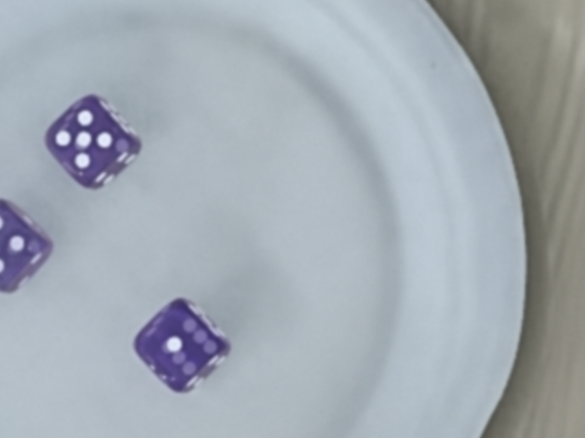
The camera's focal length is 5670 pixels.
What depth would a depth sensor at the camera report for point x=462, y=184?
Maybe 109.9 centimeters.
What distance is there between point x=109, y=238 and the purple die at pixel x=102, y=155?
Straight line: 2.1 centimeters.
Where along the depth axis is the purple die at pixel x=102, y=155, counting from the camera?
Looks like 111.0 centimeters.
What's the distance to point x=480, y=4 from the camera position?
111.3 centimeters or so.
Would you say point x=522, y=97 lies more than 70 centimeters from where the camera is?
yes
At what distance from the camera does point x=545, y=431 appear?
Approximately 110.6 centimeters.
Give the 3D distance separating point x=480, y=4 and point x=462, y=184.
They're about 3.8 centimeters apart.
